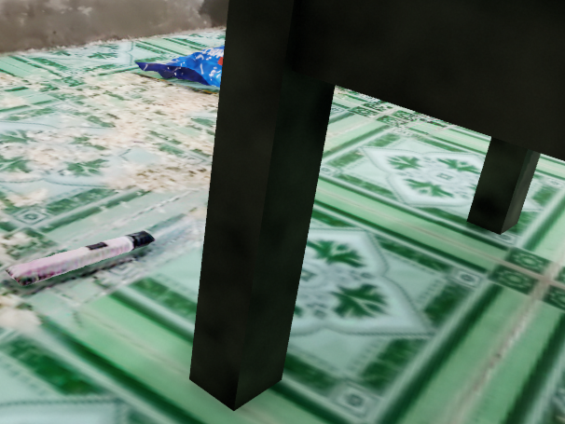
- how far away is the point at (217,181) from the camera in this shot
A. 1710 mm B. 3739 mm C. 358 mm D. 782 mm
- C.
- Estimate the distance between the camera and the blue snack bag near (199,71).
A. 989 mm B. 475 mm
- A.
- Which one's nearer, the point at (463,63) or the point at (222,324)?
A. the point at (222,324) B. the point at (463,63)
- B.
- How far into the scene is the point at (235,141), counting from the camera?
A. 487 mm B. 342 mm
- B.
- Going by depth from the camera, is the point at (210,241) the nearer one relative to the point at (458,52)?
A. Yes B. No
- B.
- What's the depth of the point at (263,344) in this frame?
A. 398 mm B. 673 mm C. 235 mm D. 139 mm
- A.
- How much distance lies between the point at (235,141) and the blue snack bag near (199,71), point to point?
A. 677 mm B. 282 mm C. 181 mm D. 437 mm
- A.
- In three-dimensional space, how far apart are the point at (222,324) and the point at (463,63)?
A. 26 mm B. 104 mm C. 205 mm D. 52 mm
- C.
